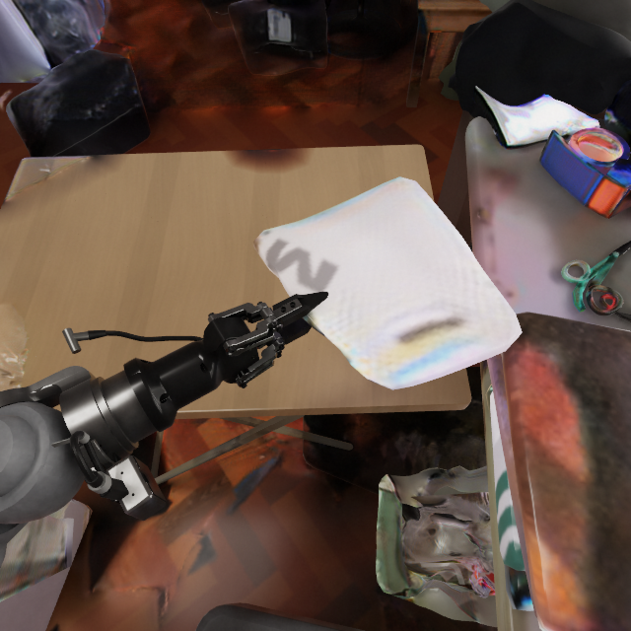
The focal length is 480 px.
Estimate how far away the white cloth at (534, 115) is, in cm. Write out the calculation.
True span ≈ 7.5 cm
Edges: (531, 145), (537, 97)
Span in pixels = √((537 − 531)² + (145 − 97)²) = 48 px
Depth = focal length × true span ÷ span in pixels = 480 × 7.5 ÷ 48 = 75.0 cm
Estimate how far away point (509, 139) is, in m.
0.791
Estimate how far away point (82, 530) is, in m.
1.215
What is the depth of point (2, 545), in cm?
41.0
